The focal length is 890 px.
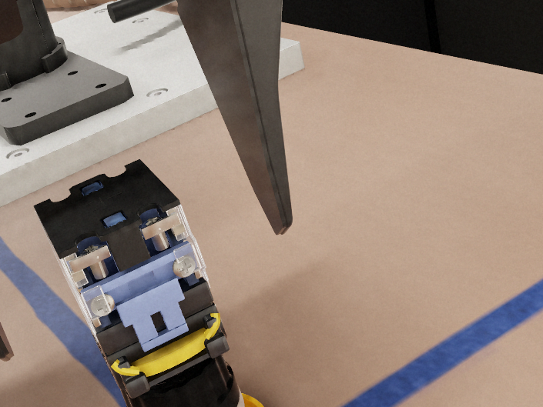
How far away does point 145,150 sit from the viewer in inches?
17.18

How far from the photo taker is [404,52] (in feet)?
1.571

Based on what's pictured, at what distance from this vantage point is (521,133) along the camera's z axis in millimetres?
366

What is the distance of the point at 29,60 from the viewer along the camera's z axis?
495 millimetres

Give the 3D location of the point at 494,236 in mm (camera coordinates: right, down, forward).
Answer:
(75, 11, 304)

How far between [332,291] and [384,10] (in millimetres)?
959

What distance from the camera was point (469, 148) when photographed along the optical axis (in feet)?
1.194

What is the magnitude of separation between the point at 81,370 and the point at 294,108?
202 mm

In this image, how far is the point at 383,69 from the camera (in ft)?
1.520

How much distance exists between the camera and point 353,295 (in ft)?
0.953

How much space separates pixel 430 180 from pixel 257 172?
0.137m

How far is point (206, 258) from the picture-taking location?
33.1 cm

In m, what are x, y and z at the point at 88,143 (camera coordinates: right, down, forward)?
(-0.089, -0.029, 0.429)

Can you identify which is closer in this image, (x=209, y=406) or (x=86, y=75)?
(x=209, y=406)

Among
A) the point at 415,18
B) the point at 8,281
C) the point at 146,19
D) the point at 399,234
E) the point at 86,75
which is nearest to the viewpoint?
the point at 399,234

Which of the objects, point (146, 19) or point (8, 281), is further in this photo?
point (146, 19)

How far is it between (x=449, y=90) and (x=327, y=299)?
0.168m
